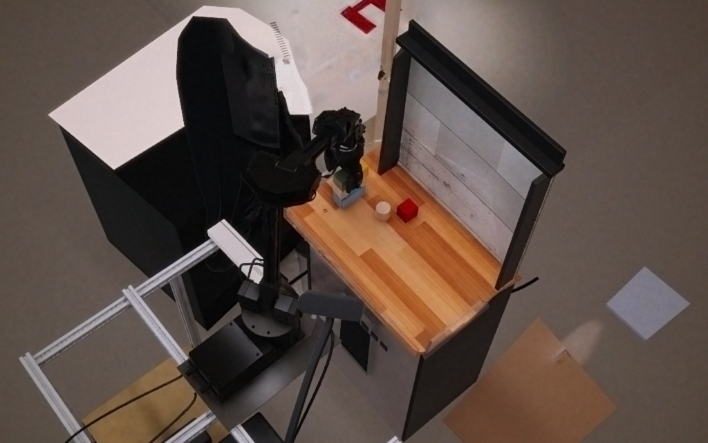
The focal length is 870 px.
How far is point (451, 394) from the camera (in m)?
1.995
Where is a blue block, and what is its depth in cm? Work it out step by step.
Position in the image: (346, 202)
Edges: (334, 201), (363, 194)
Size in the image = sqrt((363 - 334)^2 + (201 - 194)^2) = 30 px
Actual size: about 6.1 cm
Distance = focal length * actual size / size in the image = 870 * 6.1 / 30 = 176.9 cm
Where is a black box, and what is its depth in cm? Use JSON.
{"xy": [144, 197], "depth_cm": 176.0}
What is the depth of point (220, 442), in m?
1.521
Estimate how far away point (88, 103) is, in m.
1.877
